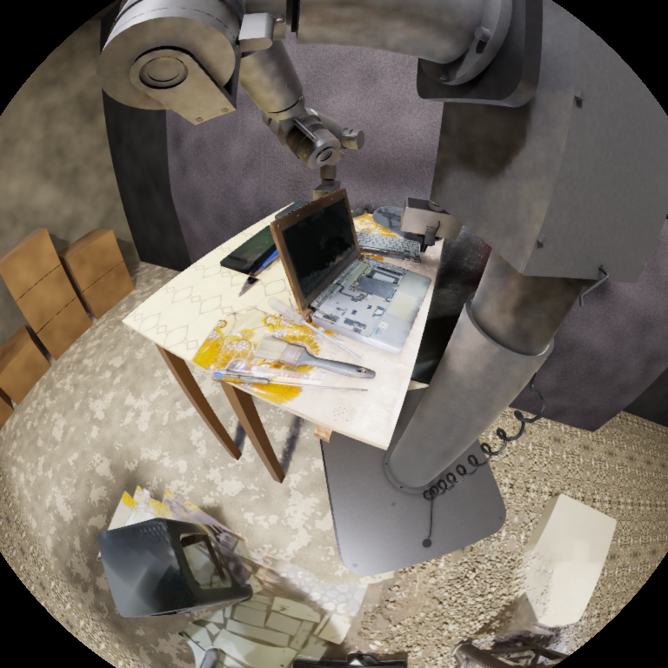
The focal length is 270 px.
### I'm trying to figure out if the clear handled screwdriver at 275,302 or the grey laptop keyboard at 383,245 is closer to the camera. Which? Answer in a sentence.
The clear handled screwdriver is in front.

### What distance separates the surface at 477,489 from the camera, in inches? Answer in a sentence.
The camera is 27.4 inches from the surface at 477,489.

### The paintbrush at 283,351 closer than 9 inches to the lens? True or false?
false

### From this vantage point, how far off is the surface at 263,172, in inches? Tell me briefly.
Close to 41.4 inches.

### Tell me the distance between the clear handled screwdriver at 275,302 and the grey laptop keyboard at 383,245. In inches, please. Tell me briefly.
Around 14.4 inches.

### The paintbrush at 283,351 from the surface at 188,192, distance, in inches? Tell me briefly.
Estimated: 54.1 inches.

